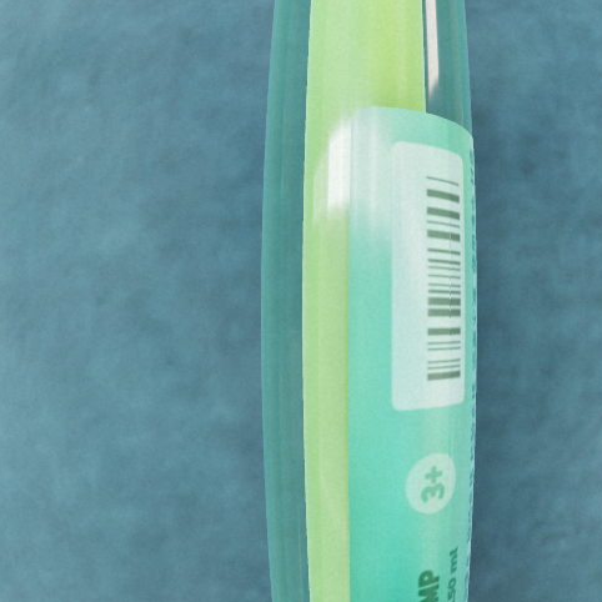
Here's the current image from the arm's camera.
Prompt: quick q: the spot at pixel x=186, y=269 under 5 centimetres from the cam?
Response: No

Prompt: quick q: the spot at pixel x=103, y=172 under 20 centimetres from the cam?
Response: Yes

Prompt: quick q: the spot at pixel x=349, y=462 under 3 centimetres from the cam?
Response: No

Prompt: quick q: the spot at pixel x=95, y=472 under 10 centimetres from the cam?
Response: No

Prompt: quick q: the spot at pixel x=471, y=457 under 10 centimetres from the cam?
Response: Yes

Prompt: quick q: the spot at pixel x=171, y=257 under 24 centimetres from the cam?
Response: Yes

